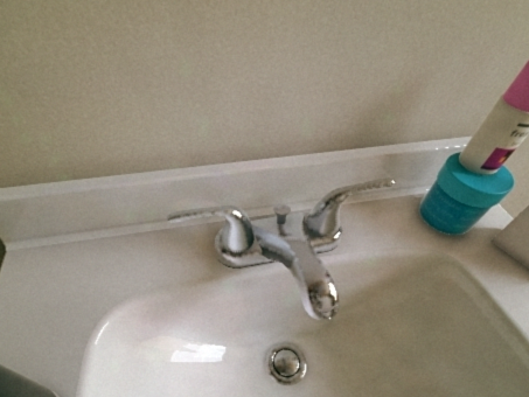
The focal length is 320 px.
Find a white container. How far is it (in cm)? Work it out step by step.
Location: (500, 143)
Opposite edges: (482, 122), (517, 146)
Apparent size = √((517 − 482)² + (146 − 122)²) = 42 px
Physical size ≈ 3.9 cm
Distance = focal length × physical size / apparent size = 320 × 3.9 / 42 = 29.7 cm
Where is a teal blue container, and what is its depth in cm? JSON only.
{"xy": [440, 204], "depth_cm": 36.2}
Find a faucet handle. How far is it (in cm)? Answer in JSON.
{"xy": [328, 221], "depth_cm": 33.4}
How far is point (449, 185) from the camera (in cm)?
34.3
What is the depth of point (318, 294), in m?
0.254
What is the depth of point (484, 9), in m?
0.283
